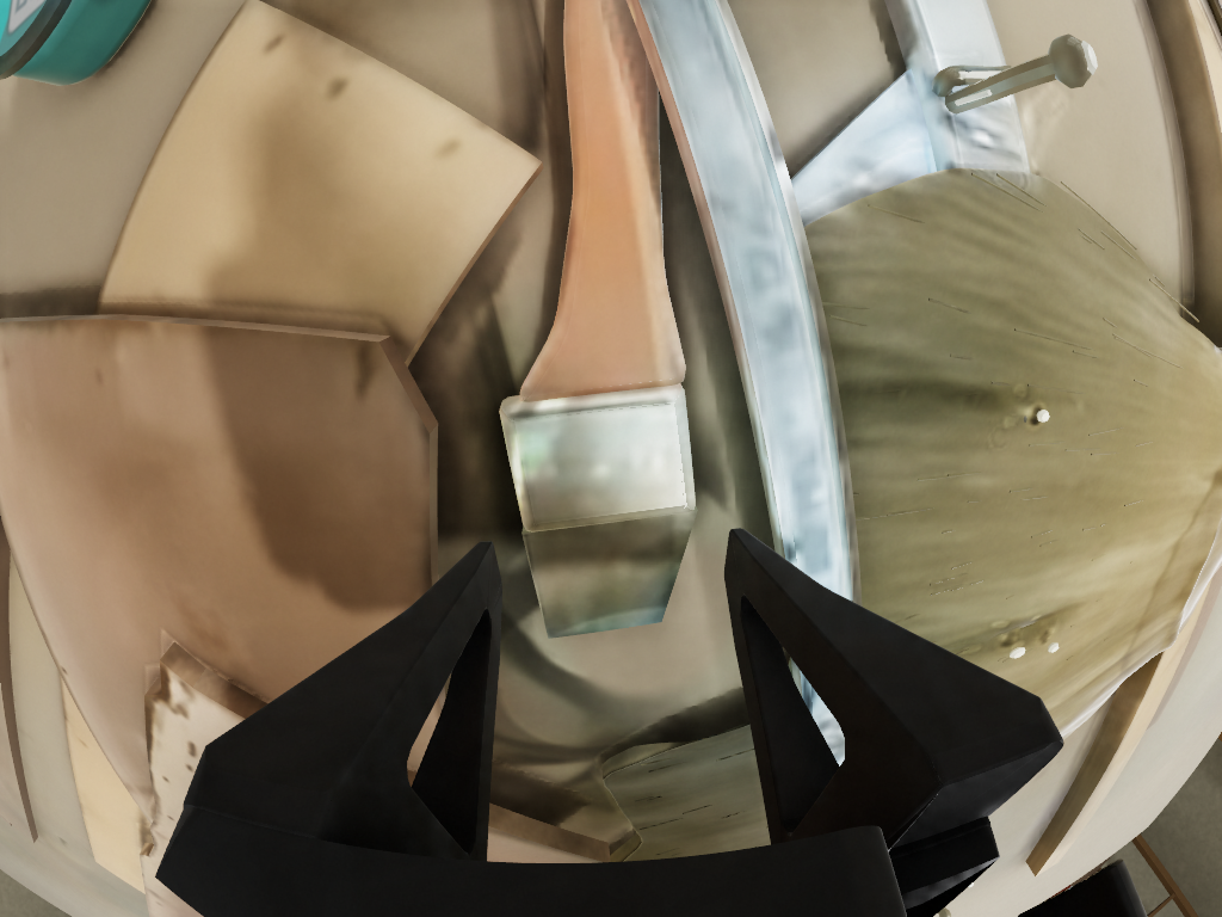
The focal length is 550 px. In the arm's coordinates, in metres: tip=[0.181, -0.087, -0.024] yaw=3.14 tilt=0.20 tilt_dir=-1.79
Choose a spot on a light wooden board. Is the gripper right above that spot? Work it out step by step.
Light wooden board: pixel (283, 216)
Spot straight below the gripper: (608, 532)
Offset right in the image ≈ -0.068 m
Offset up in the image ≈ 0.080 m
Image right, in the arm's axes = (cos(yaw), sin(yaw)) = (cos(3.14), sin(3.14)) = (-1.000, 0.002)
Image up, in the arm's axes = (-sin(yaw), cos(yaw)) = (-0.002, -1.000)
Move = offset right × image right + offset up × image up = -0.068 × (-1.000, 0.002) + 0.080 × (-0.002, -1.000) = (0.068, -0.080) m
New position = tip + move = (0.181, -0.087) + (0.068, -0.080) = (0.249, -0.167) m
Length of the move = √(0.068² + (-0.080)²) = 0.105 m
Lined up (within 0.02 m)? 0.105 ≥ 0.02, so no
